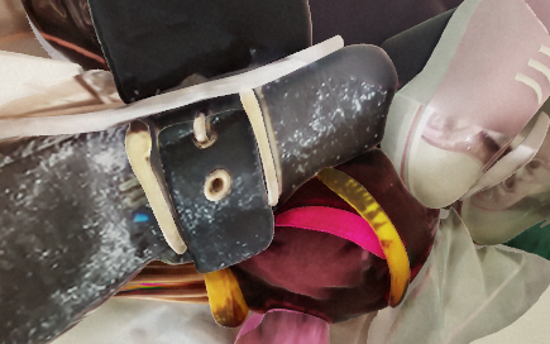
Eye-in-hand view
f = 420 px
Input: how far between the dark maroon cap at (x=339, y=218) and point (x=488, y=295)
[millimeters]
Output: It's about 106 mm.
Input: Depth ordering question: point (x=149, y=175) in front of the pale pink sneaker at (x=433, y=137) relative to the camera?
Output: Yes
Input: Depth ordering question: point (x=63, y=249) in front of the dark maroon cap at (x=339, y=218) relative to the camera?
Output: Yes
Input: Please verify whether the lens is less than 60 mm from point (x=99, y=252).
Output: No
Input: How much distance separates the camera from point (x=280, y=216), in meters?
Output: Around 0.175 m.
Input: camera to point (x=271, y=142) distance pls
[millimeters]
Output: Point (x=271, y=142) sits about 169 mm away.
